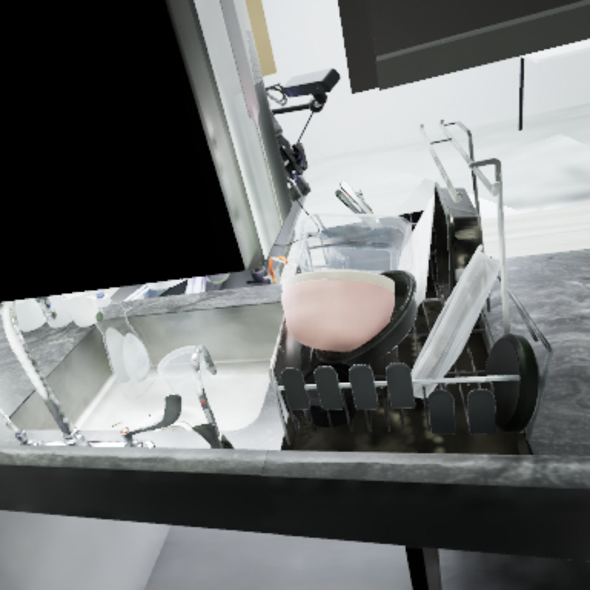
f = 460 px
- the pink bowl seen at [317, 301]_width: 5.3 inches
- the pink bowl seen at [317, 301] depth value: 22.4 inches
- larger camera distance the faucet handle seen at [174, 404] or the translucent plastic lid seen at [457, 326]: the faucet handle
